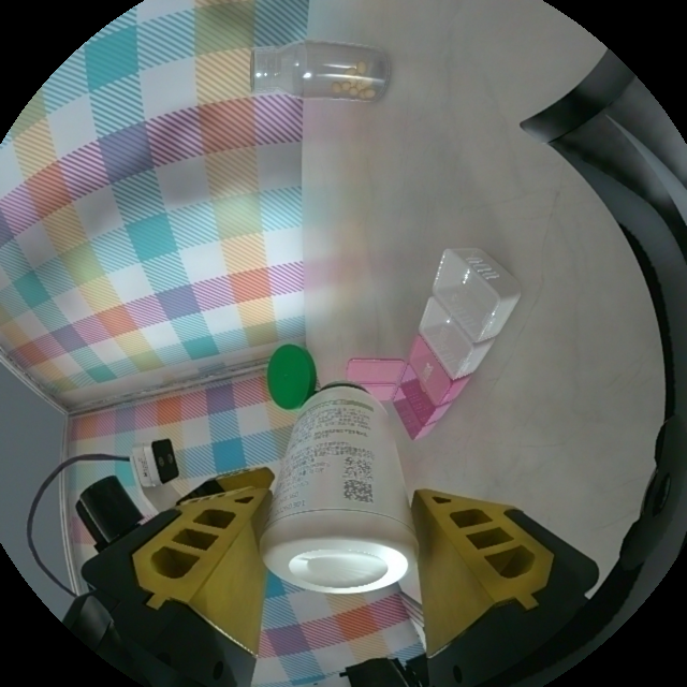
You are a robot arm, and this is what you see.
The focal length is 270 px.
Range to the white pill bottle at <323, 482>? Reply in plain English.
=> The photo places the white pill bottle at <323, 482> at a depth of 2.8 in.
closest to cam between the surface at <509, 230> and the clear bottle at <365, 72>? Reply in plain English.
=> The surface at <509, 230> and the clear bottle at <365, 72> differ in depth, and the closer of them is the surface at <509, 230>.
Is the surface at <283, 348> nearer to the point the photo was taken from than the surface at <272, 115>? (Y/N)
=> Y
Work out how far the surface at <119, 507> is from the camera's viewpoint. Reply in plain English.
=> In camera coordinates, the surface at <119, 507> has a depth of 6.8 in.
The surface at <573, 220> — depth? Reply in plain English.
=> The camera sees the surface at <573, 220> at a depth of 2.7 in.
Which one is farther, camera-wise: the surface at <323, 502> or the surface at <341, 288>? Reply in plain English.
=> Ranking the surface at <323, 502> and the surface at <341, 288> by depth, the farther comes out as the surface at <341, 288>.
